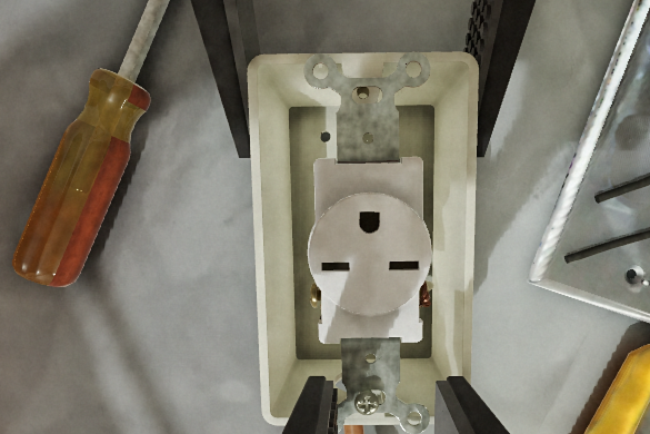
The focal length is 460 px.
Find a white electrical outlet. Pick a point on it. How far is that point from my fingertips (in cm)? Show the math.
Where the fingertips would meet: at (386, 420), depth ≈ 11.7 cm
White electrical outlet: at (382, 252), depth ≈ 12.0 cm
Ahead = object depth − fingertip depth = 12.0 − 11.7 = 0.3 cm
Right of the fingertips ≈ -0.1 cm
Down from the fingertips ≈ -4.2 cm
Distance = √(ahead² + right² + down²) = √(0.3² + (-0.1)² + (-4.2)²) = 4.2 cm
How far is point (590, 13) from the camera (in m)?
0.17
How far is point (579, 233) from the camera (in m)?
0.17
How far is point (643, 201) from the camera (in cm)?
17.0
